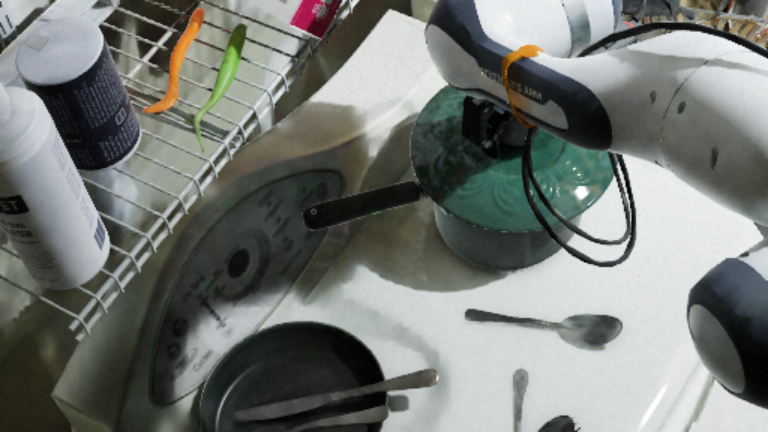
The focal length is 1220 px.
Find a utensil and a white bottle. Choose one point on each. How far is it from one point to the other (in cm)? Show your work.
Utensil: at (258, 414), depth ≈ 134.8 cm
White bottle: at (38, 215), depth ≈ 102.7 cm
Offset in the image plane ≈ 26.9 cm
Depth offset = 134.8 - 102.7 = 32.1 cm
Total distance = sqrt(offset in the image plane^2 + depth offset^2) = sqrt(26.9^2 + 32.1^2) = 41.9 cm
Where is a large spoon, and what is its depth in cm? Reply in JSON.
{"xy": [597, 329], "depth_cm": 138.4}
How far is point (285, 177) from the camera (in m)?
1.405
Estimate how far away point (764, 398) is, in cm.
82.0
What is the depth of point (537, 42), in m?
1.076
